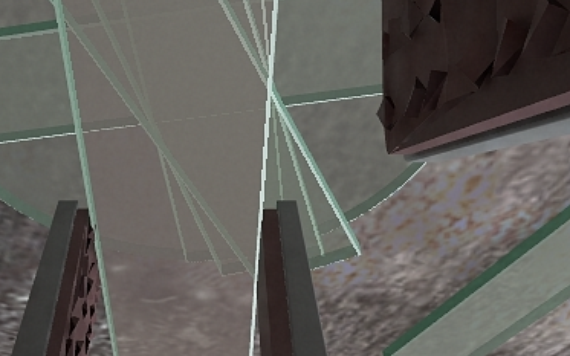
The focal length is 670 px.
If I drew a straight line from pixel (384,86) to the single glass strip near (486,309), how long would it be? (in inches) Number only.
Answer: 7.3
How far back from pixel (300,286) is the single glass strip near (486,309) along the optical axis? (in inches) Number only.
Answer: 5.1
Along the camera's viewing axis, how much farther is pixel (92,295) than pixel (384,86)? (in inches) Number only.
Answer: 1.9
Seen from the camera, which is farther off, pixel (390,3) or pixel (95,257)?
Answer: pixel (95,257)
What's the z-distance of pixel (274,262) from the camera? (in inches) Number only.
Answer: 4.3
